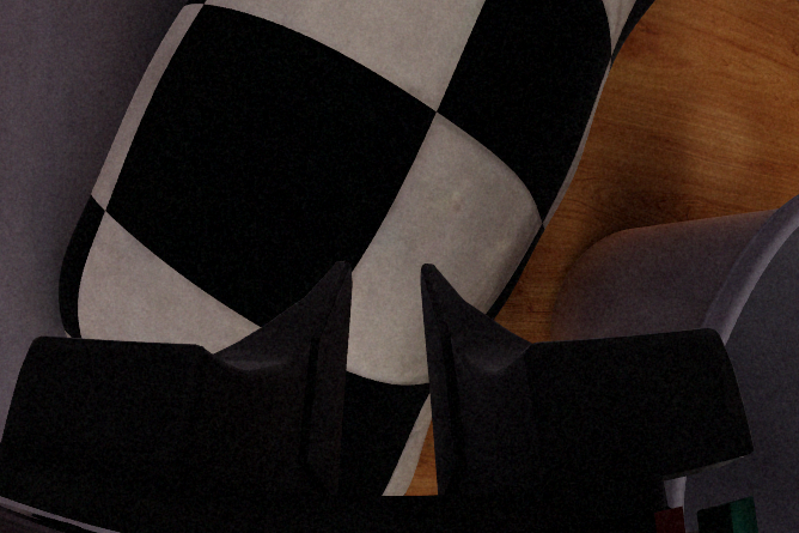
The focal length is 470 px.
Q1. In which direction and by how much should the end effector translate sideways to align with the spot at pixel x=760, y=289 in inches? No need to be exact. Leave out the unit. Use signs: + is right.
A1. +14

Q2. distance left right from fingers to the spot at pixel x=720, y=258 in inches? No need to be exact. Leave out the unit. Positive means right.
A2. +7

Q3. How far past the fingertips, in the pointing direction, is the spot at pixel x=760, y=289 in inches? No need to be exact. Leave out the unit.
A3. 3

